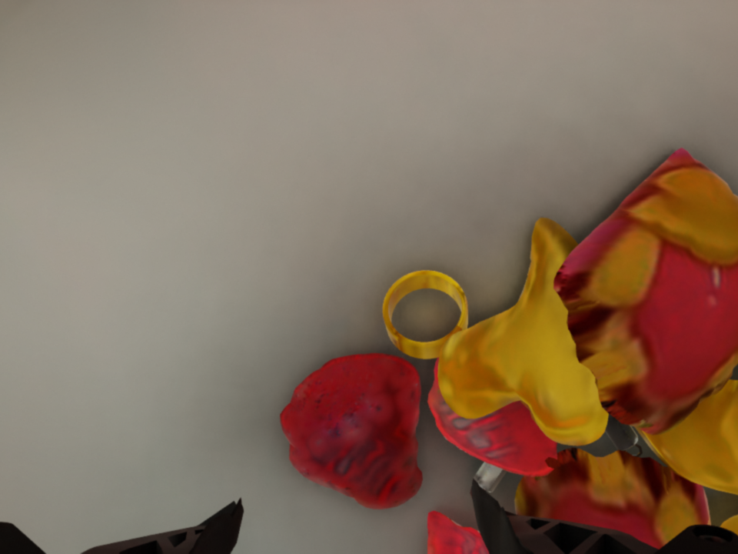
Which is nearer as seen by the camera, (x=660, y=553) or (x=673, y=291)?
(x=660, y=553)

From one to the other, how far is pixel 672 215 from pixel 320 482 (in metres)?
0.130

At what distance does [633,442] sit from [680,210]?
0.236 ft

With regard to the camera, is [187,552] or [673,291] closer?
[187,552]

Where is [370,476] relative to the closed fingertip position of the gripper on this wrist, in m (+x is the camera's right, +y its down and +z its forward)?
(0.003, 0.007, 0.044)

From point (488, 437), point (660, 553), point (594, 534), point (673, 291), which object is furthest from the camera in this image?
point (488, 437)

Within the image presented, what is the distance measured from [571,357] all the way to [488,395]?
0.032m

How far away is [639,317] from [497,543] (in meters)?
0.077

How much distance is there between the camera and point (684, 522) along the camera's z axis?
0.671 feet

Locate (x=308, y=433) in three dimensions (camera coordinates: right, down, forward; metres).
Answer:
(-0.018, 0.047, 0.215)

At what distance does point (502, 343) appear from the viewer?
8.40 inches

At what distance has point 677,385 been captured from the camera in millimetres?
192

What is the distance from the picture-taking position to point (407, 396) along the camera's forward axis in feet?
0.712

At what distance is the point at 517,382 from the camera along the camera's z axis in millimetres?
211

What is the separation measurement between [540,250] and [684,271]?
0.041 meters

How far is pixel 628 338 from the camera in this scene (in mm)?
190

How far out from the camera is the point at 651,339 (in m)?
0.190

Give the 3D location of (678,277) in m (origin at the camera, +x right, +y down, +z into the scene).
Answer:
(0.083, 0.000, 0.192)

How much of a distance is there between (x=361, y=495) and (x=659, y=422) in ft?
0.293

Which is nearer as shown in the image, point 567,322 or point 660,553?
point 660,553

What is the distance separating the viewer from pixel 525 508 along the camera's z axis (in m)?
0.209

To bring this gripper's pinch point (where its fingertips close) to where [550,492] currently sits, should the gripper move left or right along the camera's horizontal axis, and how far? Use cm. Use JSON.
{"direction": "right", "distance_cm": 5.5}

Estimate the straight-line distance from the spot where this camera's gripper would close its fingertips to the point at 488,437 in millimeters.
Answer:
61

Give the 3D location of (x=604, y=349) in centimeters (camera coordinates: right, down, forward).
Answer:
(6.3, 1.9, 19.2)

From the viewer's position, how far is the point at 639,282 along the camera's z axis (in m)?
0.191

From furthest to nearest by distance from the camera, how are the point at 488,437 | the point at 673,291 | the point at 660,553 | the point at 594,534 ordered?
the point at 488,437
the point at 673,291
the point at 594,534
the point at 660,553

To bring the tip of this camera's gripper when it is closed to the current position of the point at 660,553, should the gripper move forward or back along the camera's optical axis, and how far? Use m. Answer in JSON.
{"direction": "back", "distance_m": 0.070}
